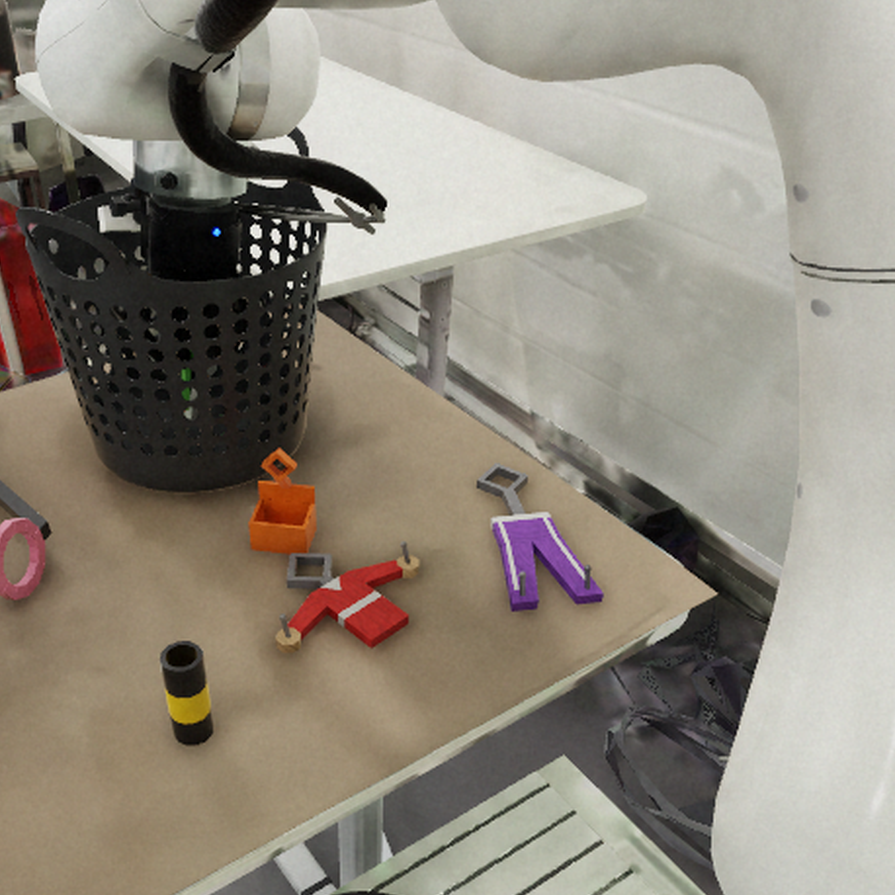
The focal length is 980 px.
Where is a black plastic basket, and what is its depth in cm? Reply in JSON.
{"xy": [184, 450], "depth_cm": 81.8}
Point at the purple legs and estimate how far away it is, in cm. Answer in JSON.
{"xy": [520, 532], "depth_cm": 79.0}
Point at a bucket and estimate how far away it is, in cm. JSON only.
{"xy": [286, 528], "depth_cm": 77.1}
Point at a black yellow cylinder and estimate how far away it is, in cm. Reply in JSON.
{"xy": [188, 720], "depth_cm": 62.1}
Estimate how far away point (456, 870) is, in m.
0.722
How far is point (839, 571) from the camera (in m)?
0.319
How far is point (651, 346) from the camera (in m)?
2.123
